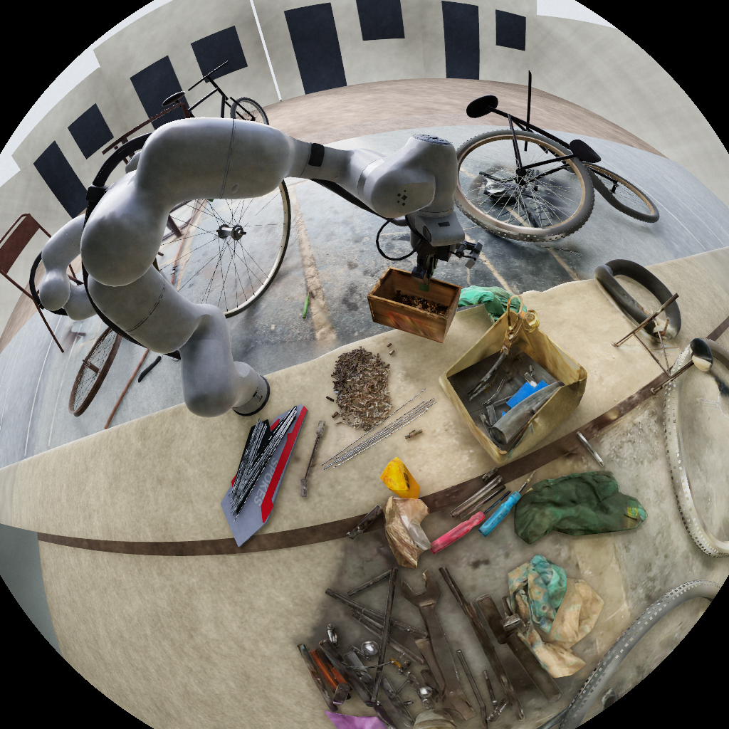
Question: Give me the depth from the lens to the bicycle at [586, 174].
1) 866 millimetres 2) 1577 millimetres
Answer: 1)

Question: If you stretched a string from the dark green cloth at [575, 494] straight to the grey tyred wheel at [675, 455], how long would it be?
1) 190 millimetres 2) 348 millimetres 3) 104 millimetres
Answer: 2)

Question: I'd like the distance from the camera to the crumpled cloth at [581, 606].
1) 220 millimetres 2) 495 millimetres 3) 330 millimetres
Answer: 3)

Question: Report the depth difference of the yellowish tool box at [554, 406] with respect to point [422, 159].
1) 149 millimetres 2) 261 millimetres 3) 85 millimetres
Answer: 1)

